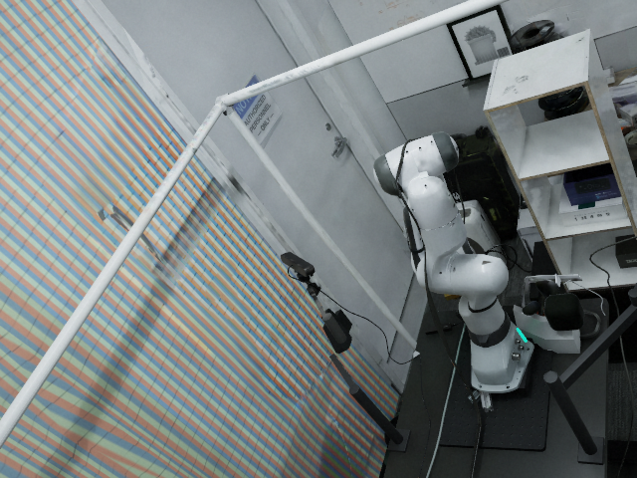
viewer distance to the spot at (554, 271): 8.2 feet
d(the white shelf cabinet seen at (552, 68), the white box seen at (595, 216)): 1.9 feet
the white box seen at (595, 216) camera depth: 7.0 feet
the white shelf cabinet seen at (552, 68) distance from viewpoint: 6.2 feet
